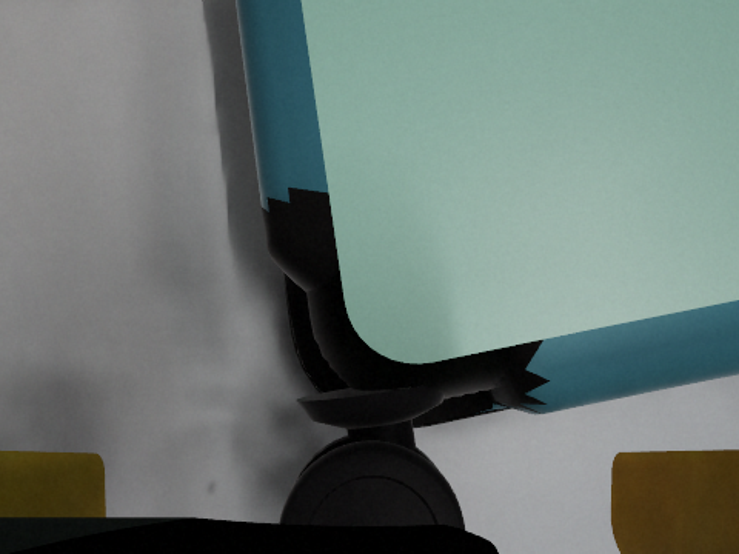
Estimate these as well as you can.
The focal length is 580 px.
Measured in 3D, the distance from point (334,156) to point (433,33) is 0.053 m.
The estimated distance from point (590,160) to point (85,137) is 0.231 m.
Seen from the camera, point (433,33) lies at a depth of 0.192 m.
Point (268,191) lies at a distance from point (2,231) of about 0.163 m.
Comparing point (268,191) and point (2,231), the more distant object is point (2,231).
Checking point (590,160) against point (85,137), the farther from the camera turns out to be point (85,137).
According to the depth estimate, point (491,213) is 0.184 m from the camera.
